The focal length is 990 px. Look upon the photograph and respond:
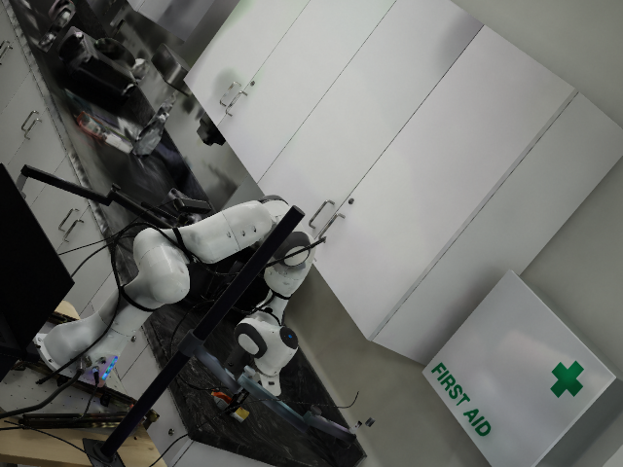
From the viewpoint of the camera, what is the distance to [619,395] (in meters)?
2.514

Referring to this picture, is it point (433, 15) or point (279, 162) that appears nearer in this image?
point (433, 15)

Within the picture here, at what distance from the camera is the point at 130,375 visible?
315.0 centimetres

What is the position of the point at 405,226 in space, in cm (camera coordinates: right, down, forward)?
(27.7, -2.2, 292.9)

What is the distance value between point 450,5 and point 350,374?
4.099ft

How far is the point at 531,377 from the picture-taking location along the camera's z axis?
2.626 meters

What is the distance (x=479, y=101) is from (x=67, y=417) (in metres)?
1.464

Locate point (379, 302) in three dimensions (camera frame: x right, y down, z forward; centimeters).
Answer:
(19.7, 19.9, 288.7)

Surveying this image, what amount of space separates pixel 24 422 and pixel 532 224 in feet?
4.978

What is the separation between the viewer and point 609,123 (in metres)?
2.783

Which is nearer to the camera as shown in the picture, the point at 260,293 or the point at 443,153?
the point at 443,153

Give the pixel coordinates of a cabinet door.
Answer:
(378, 74)

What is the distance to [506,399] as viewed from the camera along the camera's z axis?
265.7cm

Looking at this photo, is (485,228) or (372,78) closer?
(485,228)

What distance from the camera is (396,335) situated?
2905 mm

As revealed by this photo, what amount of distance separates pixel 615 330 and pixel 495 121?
0.669m

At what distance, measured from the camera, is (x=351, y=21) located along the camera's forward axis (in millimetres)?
3524

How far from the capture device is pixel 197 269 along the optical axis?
3.436 metres
